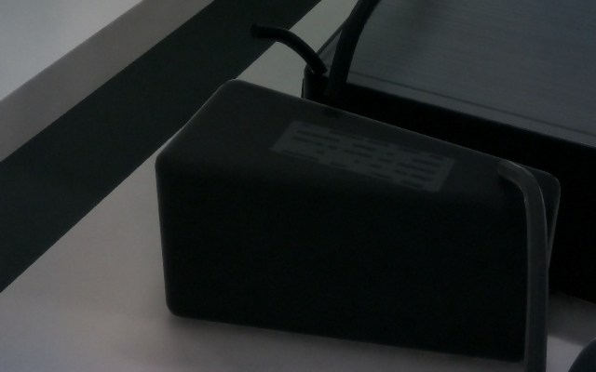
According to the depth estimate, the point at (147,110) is 174.5 cm from the camera.
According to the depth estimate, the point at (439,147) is 31.0 cm from the camera.
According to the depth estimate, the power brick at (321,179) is 30.0 cm from the camera.
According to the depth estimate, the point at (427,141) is 31.2 cm from the camera.
